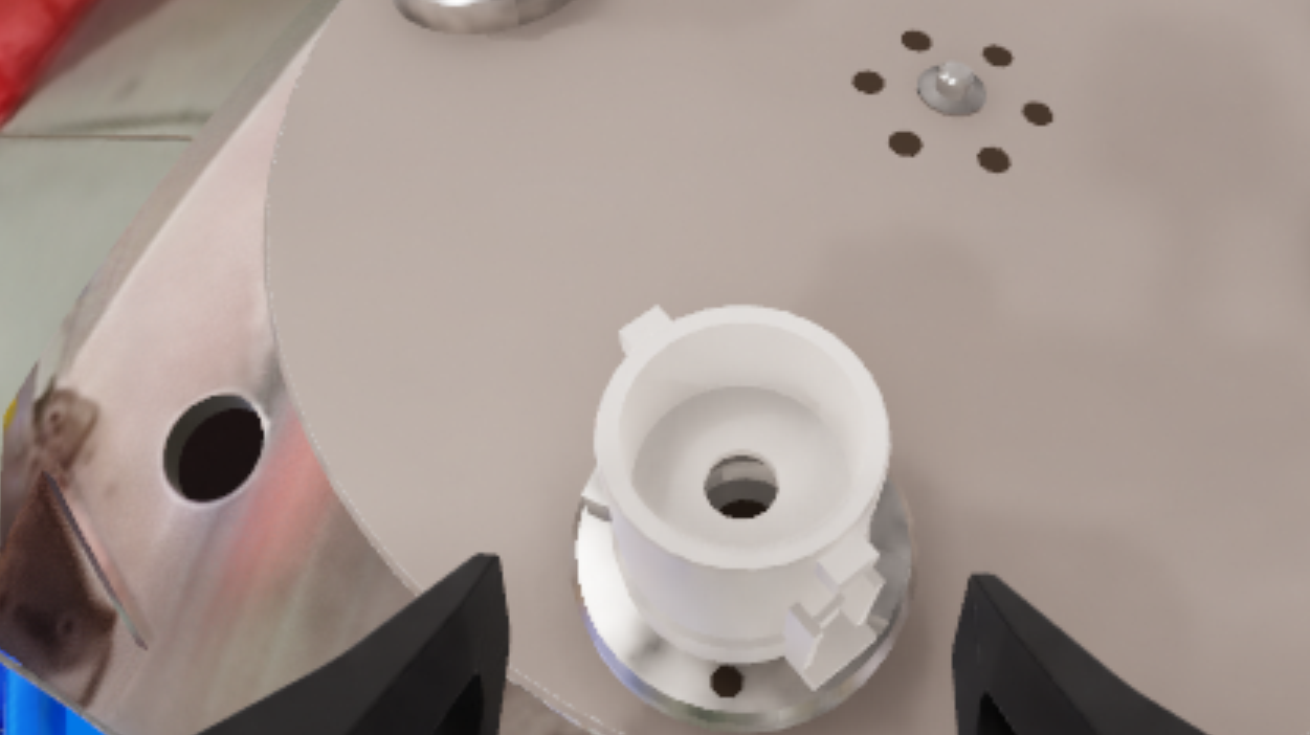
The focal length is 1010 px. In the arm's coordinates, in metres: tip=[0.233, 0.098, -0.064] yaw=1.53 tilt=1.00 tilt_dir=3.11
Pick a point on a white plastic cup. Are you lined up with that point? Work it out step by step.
White plastic cup: at (790, 369)
Where the gripper would land, going straight down: (732, 641)
Gap right in the image ≈ 0.007 m
Gap up in the image ≈ 0.031 m
Image right, in the arm's axes = (cos(yaw), sin(yaw)) = (cos(1.53), sin(1.53)) = (0.041, 0.999)
Image up, in the arm's axes = (-sin(yaw), cos(yaw)) = (-0.999, 0.041)
Move = gap right × image right + gap up × image up = 0.007 × (0.041, 0.999) + 0.031 × (-0.999, 0.041) = (-0.031, 0.008) m
Target = tip + move = (0.233, 0.098) + (-0.031, 0.008) = (0.202, 0.106) m
Distance to move = √((-0.031)² + 0.008²) = 0.032 m
Lined up (within 0.02 m)? 0.032 ≥ 0.02, so no
